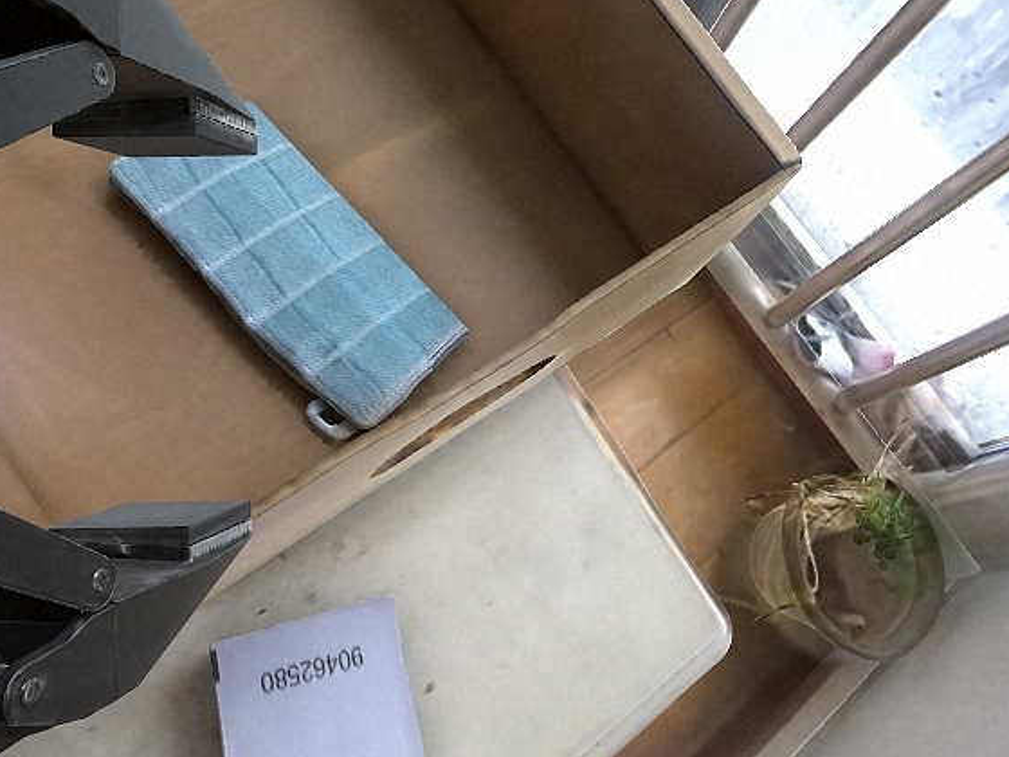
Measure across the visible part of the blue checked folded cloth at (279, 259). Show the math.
True size ≈ 6.4 cm
Opposite edges: (227, 309), (343, 199)
Apparent size = sqrt((343 - 227)^2 + (309 - 199)^2) = 160 px
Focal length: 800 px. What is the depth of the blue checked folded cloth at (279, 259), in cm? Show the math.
Depth = focal length * true size / apparent size = 800 * 6.4 / 160 = 32.0 cm
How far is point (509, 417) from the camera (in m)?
0.326
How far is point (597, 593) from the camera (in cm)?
31.4
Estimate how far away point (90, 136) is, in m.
0.134
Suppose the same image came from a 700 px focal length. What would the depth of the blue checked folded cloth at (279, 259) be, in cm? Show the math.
Depth = focal length * true size / apparent size = 700 * 6.4 / 160 = 28.0 cm
